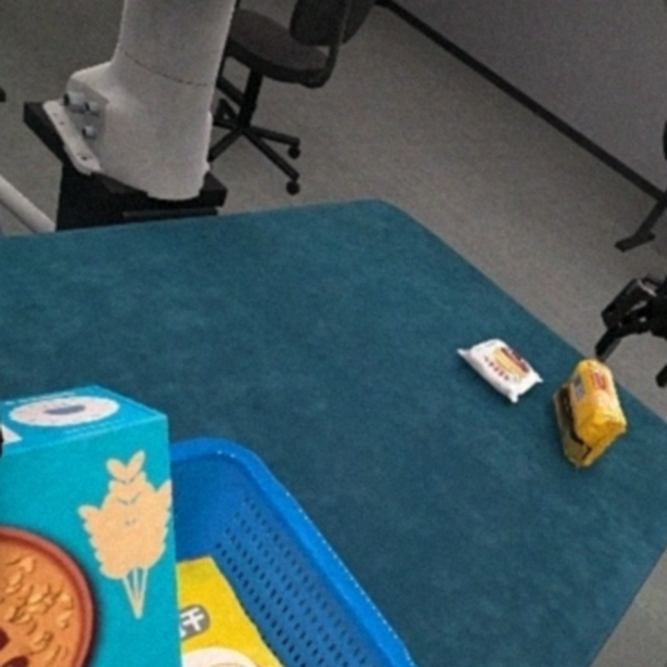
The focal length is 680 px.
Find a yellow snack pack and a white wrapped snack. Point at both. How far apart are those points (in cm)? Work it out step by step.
Yellow snack pack: pixel (585, 434), depth ≈ 83.1 cm
White wrapped snack: pixel (488, 355), depth ≈ 89.7 cm
Gap in the image plane ≈ 15.2 cm
Depth gap = 89.7 − 83.1 = 6.6 cm
Distance = √(gap in the image plane² + depth gap²) = √(15.2² + 6.6²) = 16.6 cm
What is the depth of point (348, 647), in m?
0.44
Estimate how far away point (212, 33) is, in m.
0.75
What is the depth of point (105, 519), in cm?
22.4
